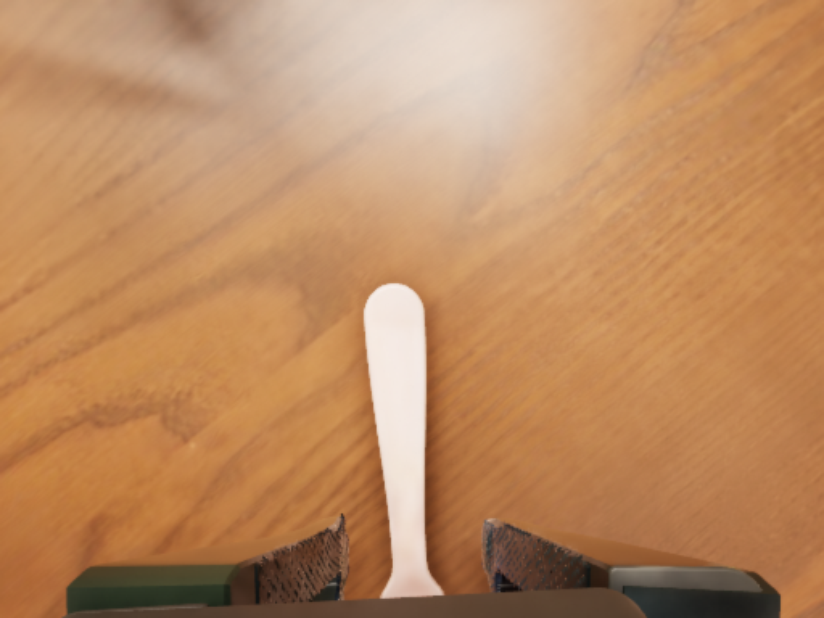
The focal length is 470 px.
Would the hand remain short of the surface at (391, 306) following a 60 millimetres forward move along its axis? -> no
From the fingertips, how far forward (along the gripper axis) is the surface at (602, 184), in millimeters? -> 49
aim check on the surface at (391, 306), tolerance 27 millimetres -> no
